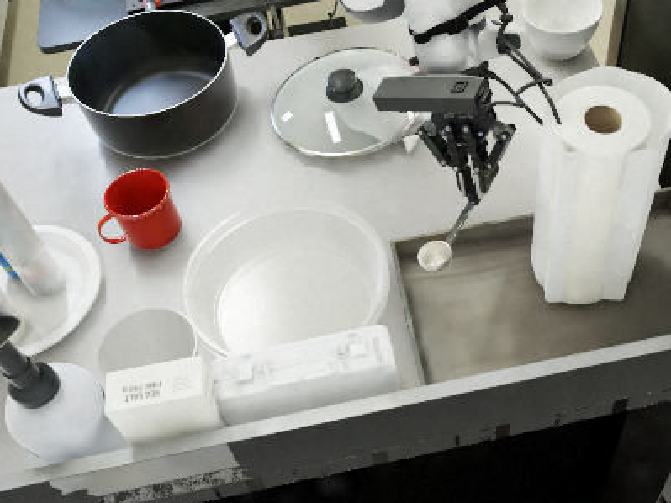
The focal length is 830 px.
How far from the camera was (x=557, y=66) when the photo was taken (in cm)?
133.8

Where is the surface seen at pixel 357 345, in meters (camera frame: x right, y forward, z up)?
(0.025, 0.915, -0.104)

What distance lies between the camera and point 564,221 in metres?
0.927

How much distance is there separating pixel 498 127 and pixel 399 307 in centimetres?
27.2

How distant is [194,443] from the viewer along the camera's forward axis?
0.907 m

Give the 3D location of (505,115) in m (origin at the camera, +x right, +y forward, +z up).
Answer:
(0.266, 1.286, 0.213)

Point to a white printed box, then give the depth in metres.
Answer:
[158,392], 0.869 metres

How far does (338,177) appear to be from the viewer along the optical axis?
49.39 inches

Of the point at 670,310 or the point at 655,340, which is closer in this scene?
the point at 655,340

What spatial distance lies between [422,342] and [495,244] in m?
0.183

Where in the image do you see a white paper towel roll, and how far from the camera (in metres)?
[604,130], 0.898 metres

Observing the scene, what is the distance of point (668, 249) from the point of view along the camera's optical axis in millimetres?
1081

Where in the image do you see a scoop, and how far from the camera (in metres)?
(434, 253), 1.013 metres

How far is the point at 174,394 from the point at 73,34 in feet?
2.813

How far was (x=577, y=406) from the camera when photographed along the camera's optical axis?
0.962 m

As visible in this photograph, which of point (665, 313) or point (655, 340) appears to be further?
point (665, 313)

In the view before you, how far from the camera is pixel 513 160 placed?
1226 millimetres

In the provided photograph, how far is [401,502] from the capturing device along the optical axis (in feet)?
4.916

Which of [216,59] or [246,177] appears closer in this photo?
[246,177]

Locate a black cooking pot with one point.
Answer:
(153, 54)

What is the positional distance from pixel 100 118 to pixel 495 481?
915 mm
